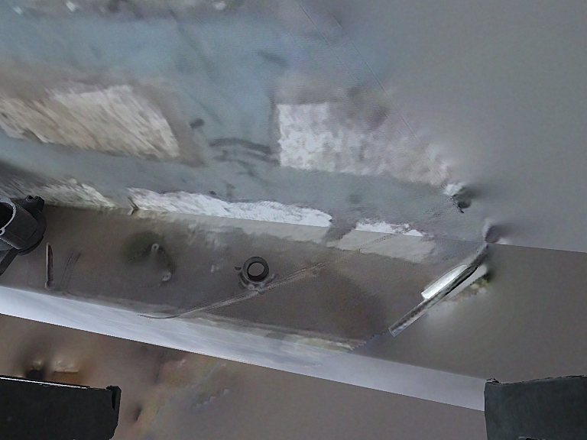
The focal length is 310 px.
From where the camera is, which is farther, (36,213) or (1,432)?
(36,213)

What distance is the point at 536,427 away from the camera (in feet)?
0.192

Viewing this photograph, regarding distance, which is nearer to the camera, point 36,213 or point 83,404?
point 83,404

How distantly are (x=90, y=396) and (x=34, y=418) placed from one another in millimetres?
15

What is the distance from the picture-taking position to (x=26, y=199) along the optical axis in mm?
633

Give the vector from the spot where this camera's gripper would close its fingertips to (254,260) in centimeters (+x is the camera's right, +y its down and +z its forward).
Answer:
(-7.4, 2.9, 50.5)

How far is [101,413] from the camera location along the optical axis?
0.228 feet

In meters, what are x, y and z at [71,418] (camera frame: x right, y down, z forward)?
(-0.044, 0.039, 0.060)

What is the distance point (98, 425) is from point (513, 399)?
0.297ft

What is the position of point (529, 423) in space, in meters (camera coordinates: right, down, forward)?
(0.046, 0.040, 0.060)

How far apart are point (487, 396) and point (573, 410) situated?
0.081 feet

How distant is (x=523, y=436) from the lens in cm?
6.2

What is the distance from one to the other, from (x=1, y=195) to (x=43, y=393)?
0.722 meters

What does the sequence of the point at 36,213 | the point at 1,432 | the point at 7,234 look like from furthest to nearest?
the point at 36,213
the point at 7,234
the point at 1,432

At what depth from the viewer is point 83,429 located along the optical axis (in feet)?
0.209

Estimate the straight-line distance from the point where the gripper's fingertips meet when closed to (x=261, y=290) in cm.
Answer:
49.7

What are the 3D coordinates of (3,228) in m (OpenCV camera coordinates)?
(-0.504, 0.015, 0.532)

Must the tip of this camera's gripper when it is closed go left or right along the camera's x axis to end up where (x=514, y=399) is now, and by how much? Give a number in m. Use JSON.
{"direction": "right", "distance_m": 0.045}

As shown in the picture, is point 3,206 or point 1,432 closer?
point 1,432

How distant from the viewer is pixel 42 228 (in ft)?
2.002

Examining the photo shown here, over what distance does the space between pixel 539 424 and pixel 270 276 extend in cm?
53.3

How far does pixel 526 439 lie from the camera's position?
0.209 feet

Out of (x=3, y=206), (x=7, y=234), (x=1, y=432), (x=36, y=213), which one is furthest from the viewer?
(x=36, y=213)

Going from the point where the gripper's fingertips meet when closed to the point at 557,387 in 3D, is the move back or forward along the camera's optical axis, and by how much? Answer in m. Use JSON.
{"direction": "back", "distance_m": 0.022}

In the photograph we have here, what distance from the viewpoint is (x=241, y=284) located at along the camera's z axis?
0.569 m

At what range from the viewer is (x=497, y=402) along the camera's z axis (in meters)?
0.070
